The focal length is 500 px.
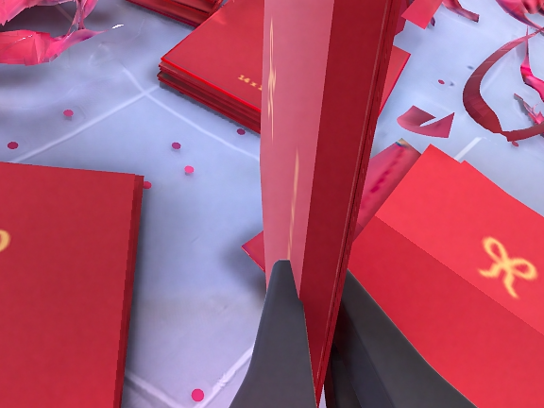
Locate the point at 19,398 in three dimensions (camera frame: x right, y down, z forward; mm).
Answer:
(-95, 73, 182)

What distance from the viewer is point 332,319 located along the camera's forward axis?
0.076 metres

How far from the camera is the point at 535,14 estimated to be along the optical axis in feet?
1.809

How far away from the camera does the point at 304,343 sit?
6.8 centimetres

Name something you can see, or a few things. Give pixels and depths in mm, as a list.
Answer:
- flat red packaging (214, 91): 316 mm

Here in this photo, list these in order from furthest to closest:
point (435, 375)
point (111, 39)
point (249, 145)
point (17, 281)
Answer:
point (111, 39)
point (249, 145)
point (17, 281)
point (435, 375)

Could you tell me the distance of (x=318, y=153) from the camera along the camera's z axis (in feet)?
0.201

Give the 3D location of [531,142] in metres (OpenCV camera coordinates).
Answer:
(0.200, -0.048, 0.402)

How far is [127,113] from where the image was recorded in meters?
0.307

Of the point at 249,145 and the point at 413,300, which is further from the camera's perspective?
the point at 249,145

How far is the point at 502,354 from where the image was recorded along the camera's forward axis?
0.237 m

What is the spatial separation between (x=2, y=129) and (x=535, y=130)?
37.6 cm

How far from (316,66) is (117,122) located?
0.858ft

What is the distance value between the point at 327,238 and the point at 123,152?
0.791ft

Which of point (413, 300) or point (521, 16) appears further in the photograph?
point (521, 16)

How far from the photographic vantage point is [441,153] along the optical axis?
1.038ft

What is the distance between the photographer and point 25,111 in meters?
0.286

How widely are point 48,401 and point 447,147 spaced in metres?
0.303
